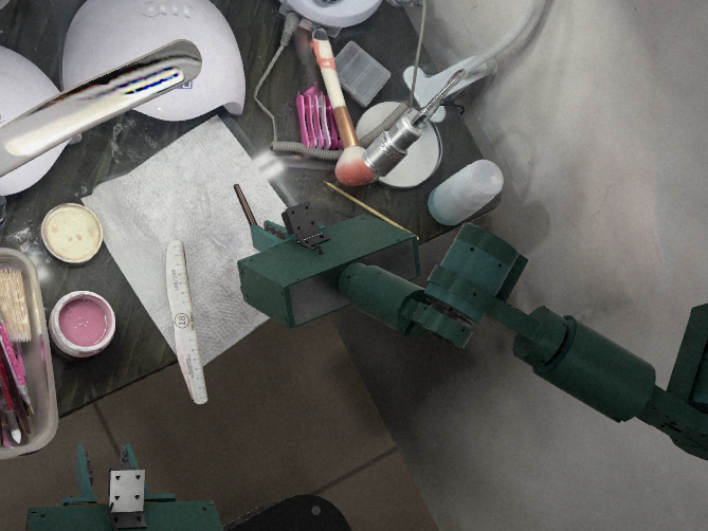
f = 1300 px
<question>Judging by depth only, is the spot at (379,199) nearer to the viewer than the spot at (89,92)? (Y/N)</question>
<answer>N.</answer>
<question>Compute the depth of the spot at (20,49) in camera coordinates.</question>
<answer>Estimated at 1.36 m.</answer>
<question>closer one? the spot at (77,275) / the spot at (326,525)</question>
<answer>The spot at (77,275), by the look of it.</answer>
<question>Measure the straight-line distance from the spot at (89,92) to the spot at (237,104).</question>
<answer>0.39 m</answer>
